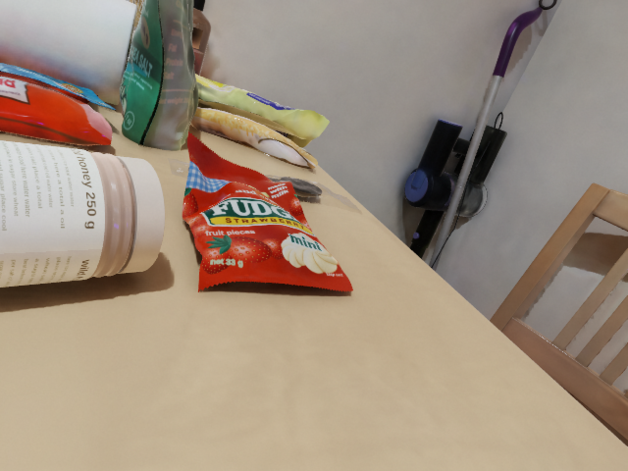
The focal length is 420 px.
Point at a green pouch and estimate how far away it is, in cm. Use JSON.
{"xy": [155, 52], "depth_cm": 34.9}
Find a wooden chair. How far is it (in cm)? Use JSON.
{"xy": [561, 360], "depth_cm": 81.0}
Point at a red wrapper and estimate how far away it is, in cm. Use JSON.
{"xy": [240, 204], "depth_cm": 27.5}
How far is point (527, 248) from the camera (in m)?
1.023
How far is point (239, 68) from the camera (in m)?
0.809
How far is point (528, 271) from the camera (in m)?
0.851
